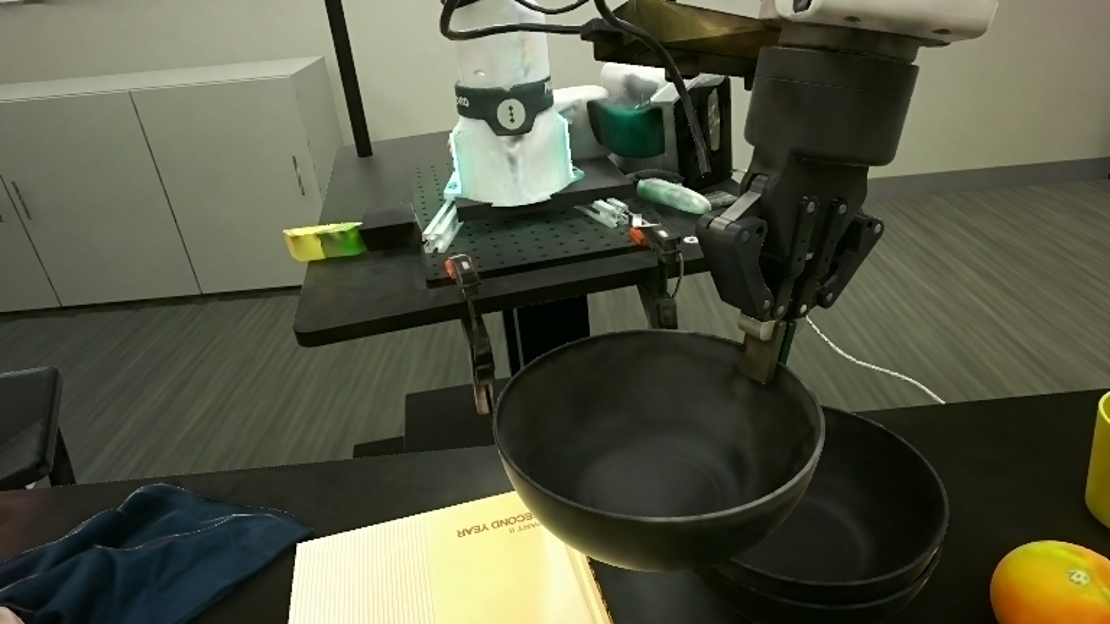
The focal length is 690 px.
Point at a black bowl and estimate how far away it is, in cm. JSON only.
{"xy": [659, 474], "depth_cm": 39.6}
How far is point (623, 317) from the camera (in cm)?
230.8
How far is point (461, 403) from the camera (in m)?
1.611
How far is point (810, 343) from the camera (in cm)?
207.6
